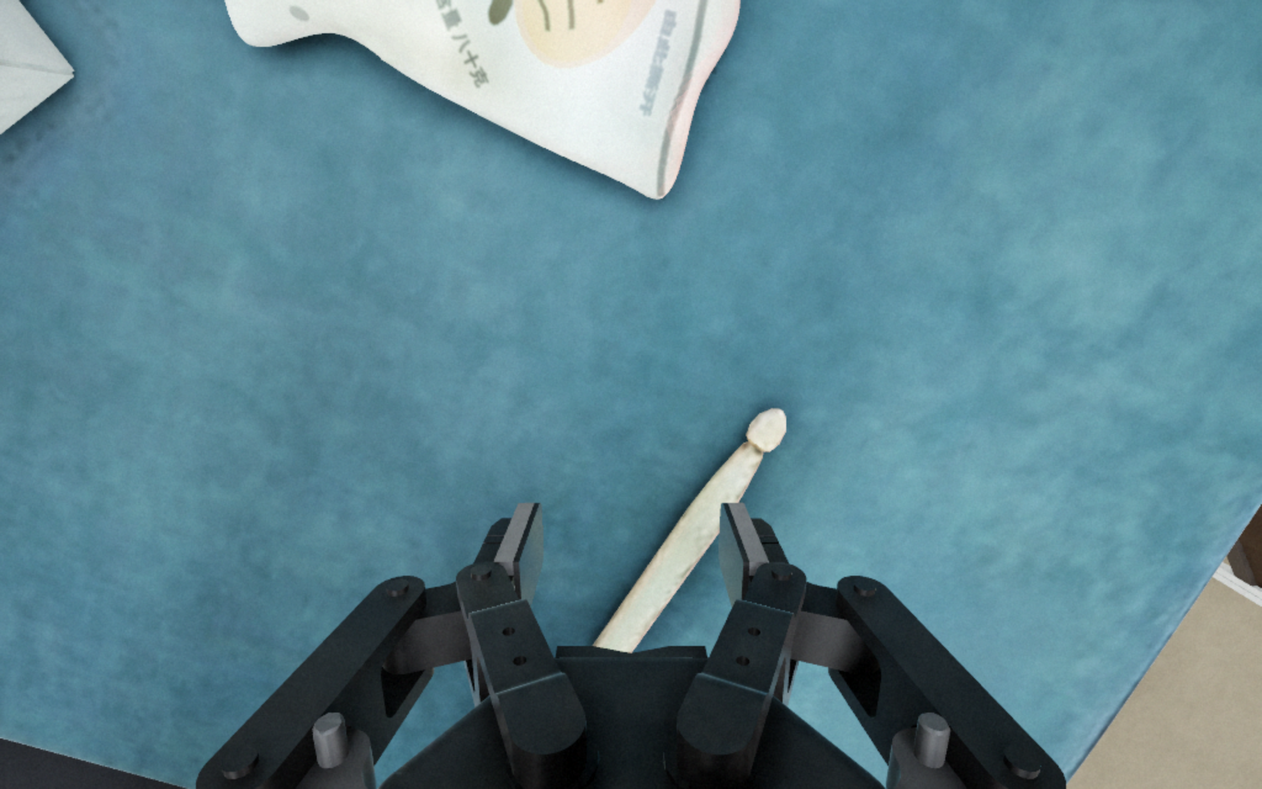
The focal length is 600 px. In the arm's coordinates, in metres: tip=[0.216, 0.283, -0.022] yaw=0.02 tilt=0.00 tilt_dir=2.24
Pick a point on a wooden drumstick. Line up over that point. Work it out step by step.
Wooden drumstick: pixel (652, 582)
Going straight down, the gripper lands at: (631, 456)
Error right in the picture: about 0.009 m
Error up in the picture: about -0.051 m
Picture right, in the arm's axes = (cos(yaw), sin(yaw)) = (cos(0.02), sin(0.02)) = (1.000, 0.020)
Picture up, in the arm's axes = (-sin(yaw), cos(yaw)) = (-0.020, 1.000)
Move = error right * picture right + error up * picture up = 0.009 * (1.000, 0.020) + (-0.051) * (-0.020, 1.000) = (0.010, -0.051) m
Goal = tip + move = (0.216, 0.283) + (0.010, -0.051) = (0.226, 0.232) m
Distance to move = sqrt(0.010^2 + (-0.051)^2) = 0.052 m
Already lined up (within 0.02 m)? 0.052 >= 0.02, so no
